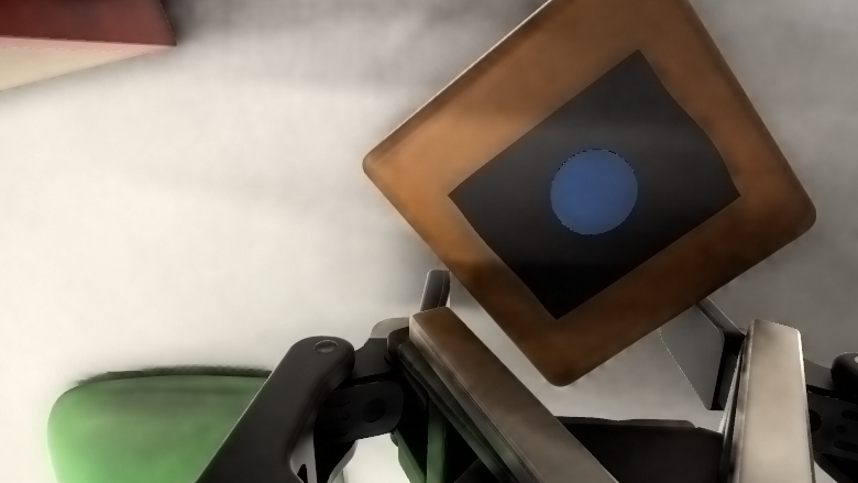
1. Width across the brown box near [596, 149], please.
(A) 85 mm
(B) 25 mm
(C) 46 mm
A
